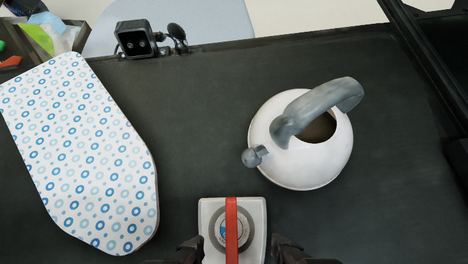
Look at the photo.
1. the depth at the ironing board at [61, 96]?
approx. 0.279 metres
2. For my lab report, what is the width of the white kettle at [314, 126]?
approx. 0.109 metres
